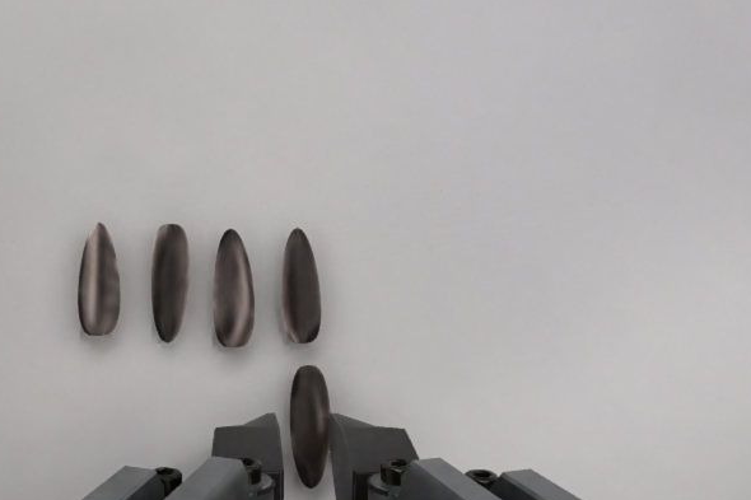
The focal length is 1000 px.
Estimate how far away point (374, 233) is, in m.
0.249
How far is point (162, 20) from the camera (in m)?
0.268
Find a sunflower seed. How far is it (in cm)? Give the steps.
Position in the image: (317, 430)
Edge pixels: (307, 487), (311, 365)
Apparent size = √((311 - 307)² + (487 - 365)²) = 122 px
Real size ≈ 2.7 cm
Depth = focal length · real size / apparent size = 1000 · 2.7 / 122 = 22.1 cm
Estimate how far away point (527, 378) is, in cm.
23.7
